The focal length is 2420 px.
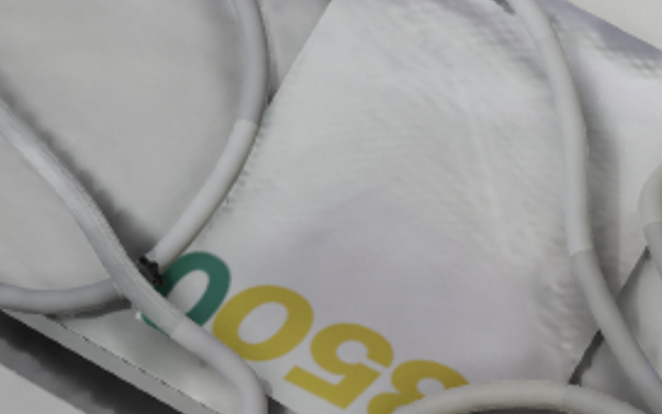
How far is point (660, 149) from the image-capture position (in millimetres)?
708

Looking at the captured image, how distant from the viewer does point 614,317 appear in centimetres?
66.7

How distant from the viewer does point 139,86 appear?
73.9cm

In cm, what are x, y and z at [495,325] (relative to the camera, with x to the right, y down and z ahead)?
(4.7, 3.4, 69.0)

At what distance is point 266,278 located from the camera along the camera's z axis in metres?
0.703

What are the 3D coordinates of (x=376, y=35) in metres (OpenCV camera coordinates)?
(0.014, -0.052, 0.732)

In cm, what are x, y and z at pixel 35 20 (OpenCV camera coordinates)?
(-9.1, -5.7, 75.2)

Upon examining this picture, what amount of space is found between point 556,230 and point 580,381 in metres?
0.045

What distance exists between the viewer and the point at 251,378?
26.74 inches

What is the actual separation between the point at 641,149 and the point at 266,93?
0.113 metres

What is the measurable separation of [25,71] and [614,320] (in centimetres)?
20.2

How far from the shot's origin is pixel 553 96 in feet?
2.260

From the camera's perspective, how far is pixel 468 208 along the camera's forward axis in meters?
0.705

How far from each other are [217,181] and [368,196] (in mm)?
45

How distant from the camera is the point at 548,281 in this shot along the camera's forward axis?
2.278 ft

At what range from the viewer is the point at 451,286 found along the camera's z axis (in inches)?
27.39
